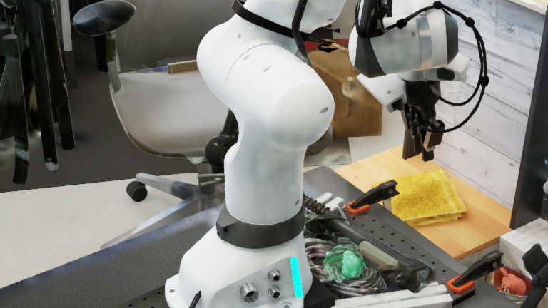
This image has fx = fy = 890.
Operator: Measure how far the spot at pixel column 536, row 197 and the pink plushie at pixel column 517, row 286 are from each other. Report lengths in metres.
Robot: around 0.20m
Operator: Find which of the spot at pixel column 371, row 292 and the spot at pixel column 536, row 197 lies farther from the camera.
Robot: the spot at pixel column 536, row 197
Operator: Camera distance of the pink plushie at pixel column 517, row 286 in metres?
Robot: around 1.73m
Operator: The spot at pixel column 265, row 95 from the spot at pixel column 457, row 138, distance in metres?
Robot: around 0.97m
